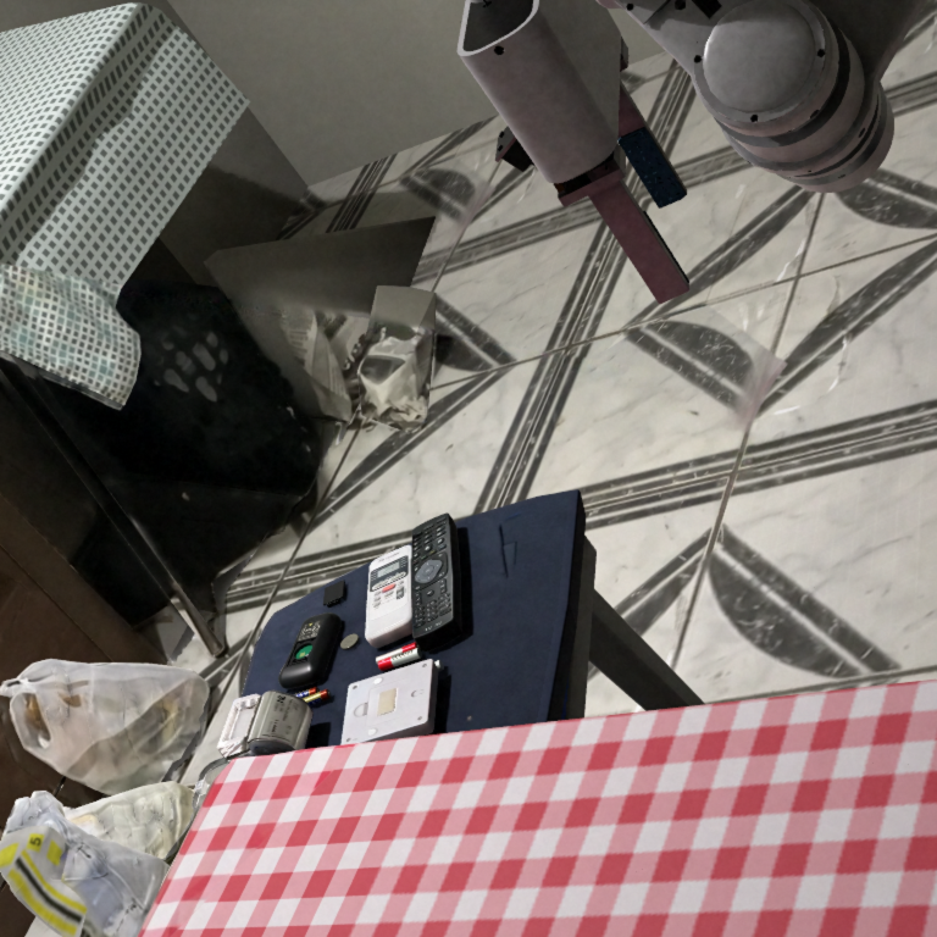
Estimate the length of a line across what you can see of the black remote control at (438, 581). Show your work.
True size ≈ 4.9 cm
Edge pixels: (411, 582), (461, 581)
Size in the image = √((461 − 411)² + (582 − 581)²) = 50 px
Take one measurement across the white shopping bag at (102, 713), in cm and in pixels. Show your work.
True size ≈ 19.6 cm
Edge pixels: (100, 791), (105, 662)
Size in the image = √((105 − 100)² + (791 − 662)²) = 129 px
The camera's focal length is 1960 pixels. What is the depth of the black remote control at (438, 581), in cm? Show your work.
Depth = focal length × true size / size in the image = 1960 × 4.9 / 50 = 192.1 cm
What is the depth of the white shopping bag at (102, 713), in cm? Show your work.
Depth = focal length × true size / size in the image = 1960 × 19.6 / 129 = 297.8 cm
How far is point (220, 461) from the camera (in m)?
3.32
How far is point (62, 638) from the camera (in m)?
3.12
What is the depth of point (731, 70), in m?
0.88
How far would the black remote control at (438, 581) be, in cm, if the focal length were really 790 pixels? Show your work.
Depth = focal length × true size / size in the image = 790 × 4.9 / 50 = 77.4 cm
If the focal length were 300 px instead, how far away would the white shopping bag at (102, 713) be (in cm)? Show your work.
Depth = focal length × true size / size in the image = 300 × 19.6 / 129 = 45.6 cm
